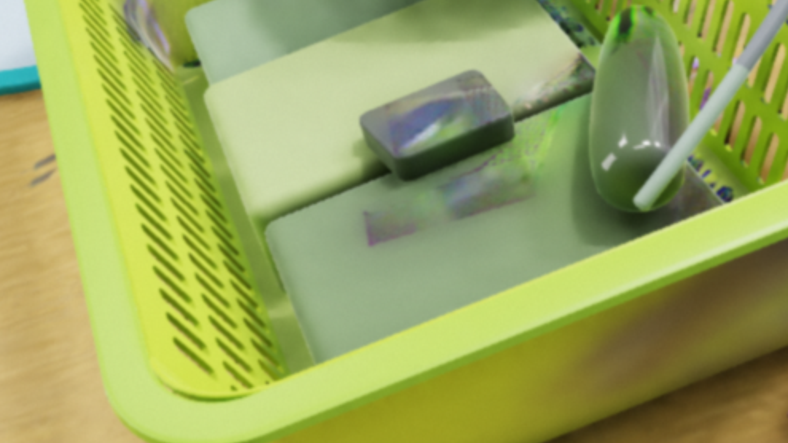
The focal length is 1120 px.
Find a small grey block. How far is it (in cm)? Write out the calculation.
Location: (470, 120)
Endpoints: (372, 152), (504, 99)
Apparent size = sqrt((504 - 372)**2 + (152 - 99)**2) = 142 px
True size ~ 3.7 cm
Distance = focal length * true size / apparent size = 1120 * 3.7 / 142 = 29.2 cm
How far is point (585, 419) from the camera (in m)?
0.272
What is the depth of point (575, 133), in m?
0.288
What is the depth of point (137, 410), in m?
0.213
